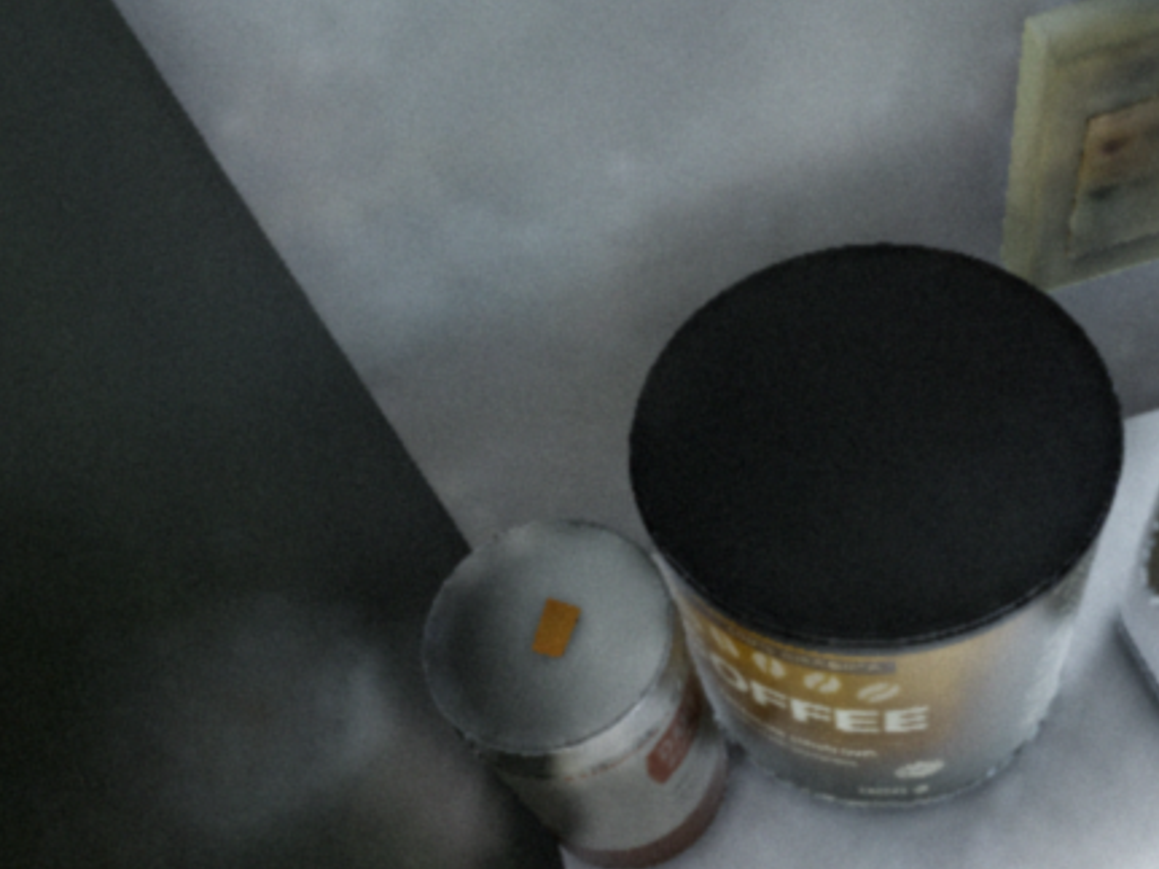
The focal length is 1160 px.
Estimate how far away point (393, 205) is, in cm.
42.2
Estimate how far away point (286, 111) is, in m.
0.381
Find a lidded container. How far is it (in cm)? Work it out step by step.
Location: (638, 805)
Edge pixels: (549, 831), (720, 732)
Size in the image = √((720 - 549)² + (831 - 732)²) = 198 px
Physical size ≈ 8.0 cm
Depth = focal length · physical size / size in the image = 1160 · 8.0 / 198 = 46.9 cm
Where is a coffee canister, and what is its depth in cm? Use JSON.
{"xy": [934, 725], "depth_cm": 40.8}
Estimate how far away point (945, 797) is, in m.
0.479
